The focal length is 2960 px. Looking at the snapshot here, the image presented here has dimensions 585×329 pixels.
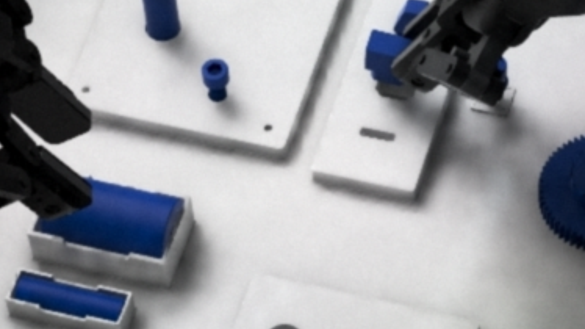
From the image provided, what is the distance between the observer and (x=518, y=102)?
1389 mm

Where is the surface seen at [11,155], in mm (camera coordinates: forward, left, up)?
(1130, 107, 3)

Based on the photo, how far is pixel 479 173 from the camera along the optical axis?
1366mm

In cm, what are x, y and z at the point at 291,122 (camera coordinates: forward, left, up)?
(137.9, 0.0, 1.9)

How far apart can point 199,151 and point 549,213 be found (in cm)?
16.8

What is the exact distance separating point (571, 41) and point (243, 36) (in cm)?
15.7

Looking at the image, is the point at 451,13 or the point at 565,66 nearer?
the point at 451,13

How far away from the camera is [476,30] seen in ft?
4.189

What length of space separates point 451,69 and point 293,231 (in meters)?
0.136

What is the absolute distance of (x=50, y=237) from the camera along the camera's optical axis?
133.4cm

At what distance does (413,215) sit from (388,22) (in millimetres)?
108

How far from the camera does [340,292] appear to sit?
131.5 cm

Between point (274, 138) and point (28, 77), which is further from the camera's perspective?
point (274, 138)

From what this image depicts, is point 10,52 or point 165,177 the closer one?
point 10,52

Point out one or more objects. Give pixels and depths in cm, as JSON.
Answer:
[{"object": "thin blue cylinder", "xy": [74, 306], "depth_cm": 132.0}, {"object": "small blue bolt", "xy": [211, 75], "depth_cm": 137.4}, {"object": "thick blue cylinder", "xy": [130, 226], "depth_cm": 132.3}, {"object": "large blue gear", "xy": [577, 190], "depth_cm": 133.2}]

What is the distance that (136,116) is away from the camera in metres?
1.387

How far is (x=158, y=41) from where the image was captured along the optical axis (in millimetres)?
1412

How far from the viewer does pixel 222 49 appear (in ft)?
4.617
